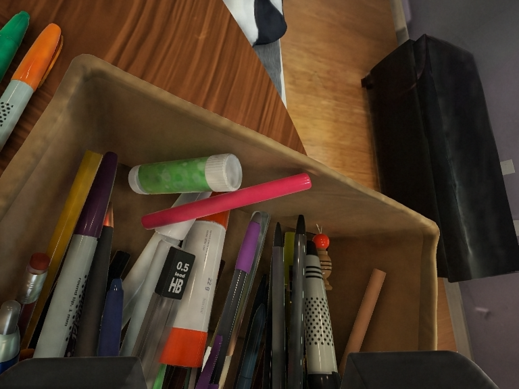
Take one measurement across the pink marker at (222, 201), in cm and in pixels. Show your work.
Actual span: about 9.3 cm
Endpoints: (141, 223), (310, 179)
Span in the image = sqrt((310 - 141)^2 + (223 - 179)^2) = 175 px
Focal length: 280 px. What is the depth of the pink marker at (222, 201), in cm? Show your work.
Depth = focal length * actual span / span in the image = 280 * 9.3 / 175 = 14.9 cm
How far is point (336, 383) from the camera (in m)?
0.16
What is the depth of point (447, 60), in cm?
140.5
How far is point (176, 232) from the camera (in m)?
0.16
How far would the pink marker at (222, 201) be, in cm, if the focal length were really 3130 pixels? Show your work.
Depth = focal length * actual span / span in the image = 3130 * 9.3 / 175 = 166.3 cm
